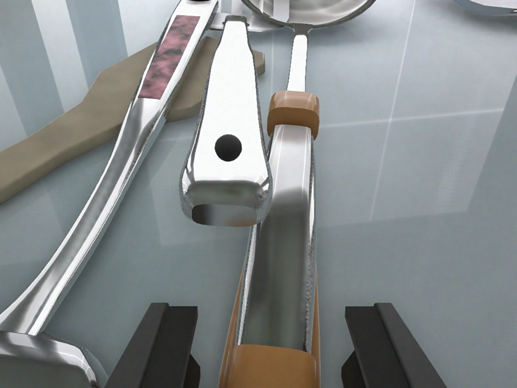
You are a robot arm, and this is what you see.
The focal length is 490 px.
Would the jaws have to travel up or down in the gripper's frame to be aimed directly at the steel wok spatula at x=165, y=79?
up
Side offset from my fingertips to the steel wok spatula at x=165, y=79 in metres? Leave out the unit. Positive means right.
-0.050
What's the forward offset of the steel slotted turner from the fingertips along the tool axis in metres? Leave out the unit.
0.011
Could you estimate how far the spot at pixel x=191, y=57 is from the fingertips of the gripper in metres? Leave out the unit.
0.181
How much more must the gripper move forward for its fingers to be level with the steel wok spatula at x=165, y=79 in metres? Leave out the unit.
0.139
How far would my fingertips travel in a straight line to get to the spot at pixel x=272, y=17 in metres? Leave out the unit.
0.251
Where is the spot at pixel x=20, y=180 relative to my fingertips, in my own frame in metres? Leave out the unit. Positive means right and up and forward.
[-0.100, 0.020, 0.080]
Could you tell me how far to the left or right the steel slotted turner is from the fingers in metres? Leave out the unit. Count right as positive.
-0.016
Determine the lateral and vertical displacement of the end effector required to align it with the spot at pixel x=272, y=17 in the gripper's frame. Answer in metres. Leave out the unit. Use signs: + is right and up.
[0.006, 0.086]
